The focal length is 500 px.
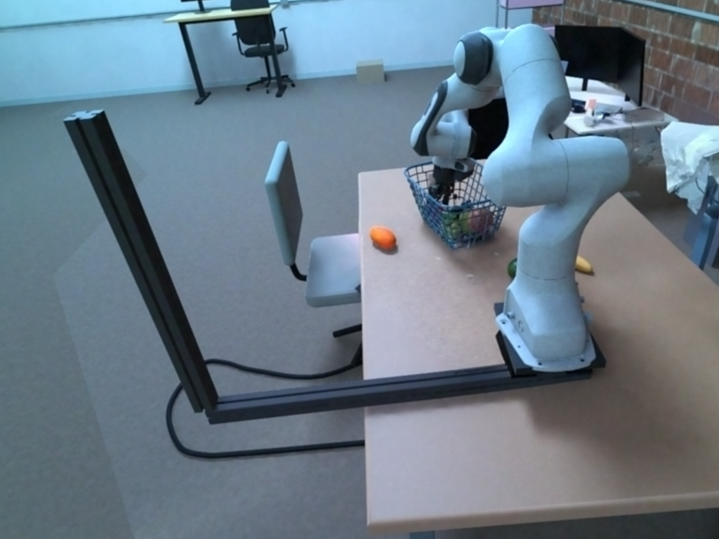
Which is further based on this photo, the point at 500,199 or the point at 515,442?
the point at 515,442

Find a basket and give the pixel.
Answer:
(432, 226)

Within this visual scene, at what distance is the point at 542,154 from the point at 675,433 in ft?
1.877

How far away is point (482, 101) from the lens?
3.912 feet

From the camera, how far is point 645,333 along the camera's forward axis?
1.100m

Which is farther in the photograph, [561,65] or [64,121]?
[561,65]

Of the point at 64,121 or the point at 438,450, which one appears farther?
the point at 438,450

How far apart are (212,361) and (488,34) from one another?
182.4 cm

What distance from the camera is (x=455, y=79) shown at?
119.7 centimetres

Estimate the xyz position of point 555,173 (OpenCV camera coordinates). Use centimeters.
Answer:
(32.4, -15.8, 80.2)

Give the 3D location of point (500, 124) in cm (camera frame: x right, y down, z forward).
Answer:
(88.0, -90.3, 305.7)

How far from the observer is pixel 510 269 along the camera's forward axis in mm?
1303

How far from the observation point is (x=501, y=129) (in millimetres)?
3074

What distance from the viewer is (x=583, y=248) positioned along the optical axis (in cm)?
141.5

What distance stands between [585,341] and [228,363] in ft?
5.535

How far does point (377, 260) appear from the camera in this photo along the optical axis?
58.75 inches

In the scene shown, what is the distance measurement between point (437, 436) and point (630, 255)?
823mm

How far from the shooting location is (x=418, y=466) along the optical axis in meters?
0.900
